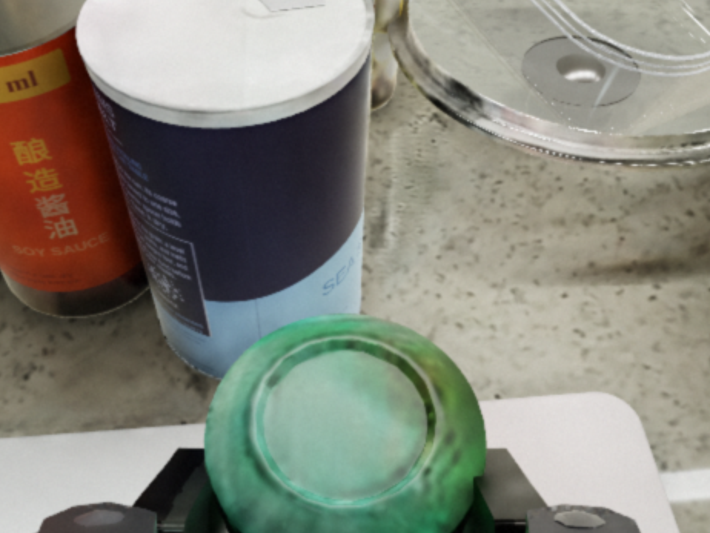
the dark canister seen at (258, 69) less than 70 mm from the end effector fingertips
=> No
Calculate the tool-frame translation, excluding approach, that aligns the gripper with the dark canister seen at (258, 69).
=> Left by 24 mm, up by 90 mm
